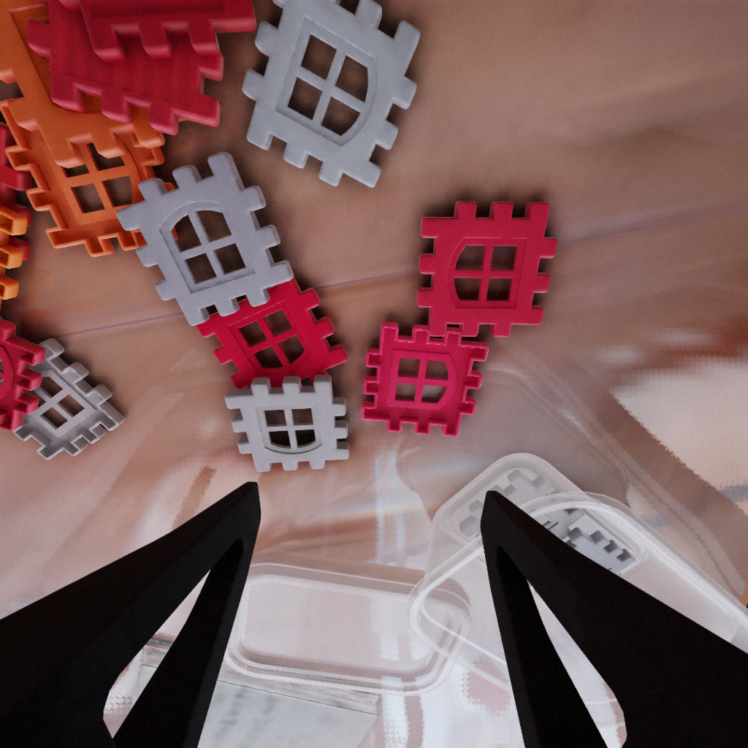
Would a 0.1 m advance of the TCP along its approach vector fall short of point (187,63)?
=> no
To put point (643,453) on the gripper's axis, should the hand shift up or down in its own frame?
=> In the tool frame, the vertical direction toward point (643,453) is down.
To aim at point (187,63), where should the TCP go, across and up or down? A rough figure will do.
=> Move 0.06 m left and 0.12 m up to align with point (187,63).
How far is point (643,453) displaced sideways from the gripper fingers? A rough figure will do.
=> Roughly 0.14 m right.
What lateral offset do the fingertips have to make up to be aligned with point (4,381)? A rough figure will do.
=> For point (4,381): 0.17 m left.
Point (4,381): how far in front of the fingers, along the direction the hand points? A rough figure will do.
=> 0.07 m or so.
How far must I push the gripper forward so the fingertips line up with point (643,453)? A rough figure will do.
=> 0.08 m forward.
